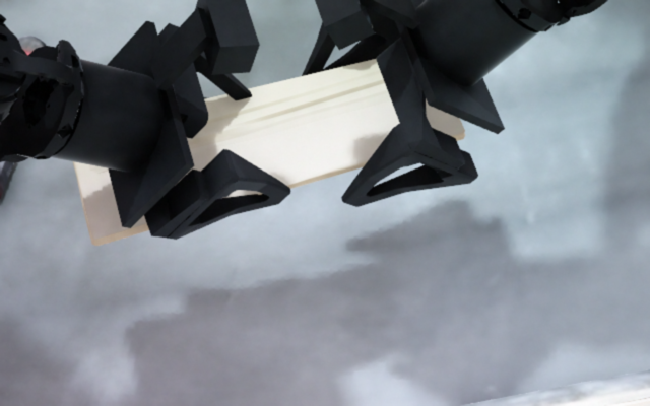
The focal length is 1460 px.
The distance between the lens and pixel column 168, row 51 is 80.3 cm.
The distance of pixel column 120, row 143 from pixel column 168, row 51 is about 5.8 cm.
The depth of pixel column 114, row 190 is 85.0 cm.
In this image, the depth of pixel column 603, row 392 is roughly 93.3 cm.
